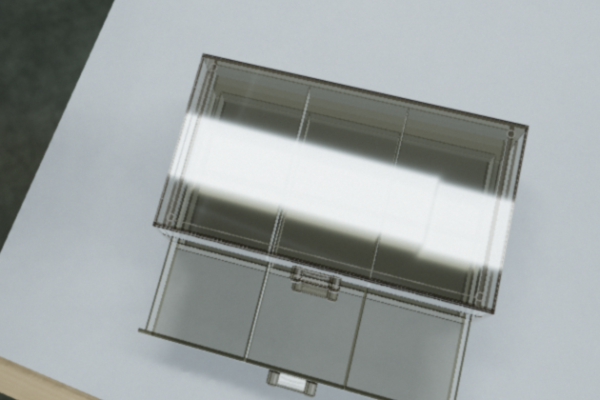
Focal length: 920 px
the smoky clear drawer box seen at column 306, row 286 depth estimate ... 68 centimetres
the smoky clear drawer box seen at column 306, row 286 span across ... 24 centimetres
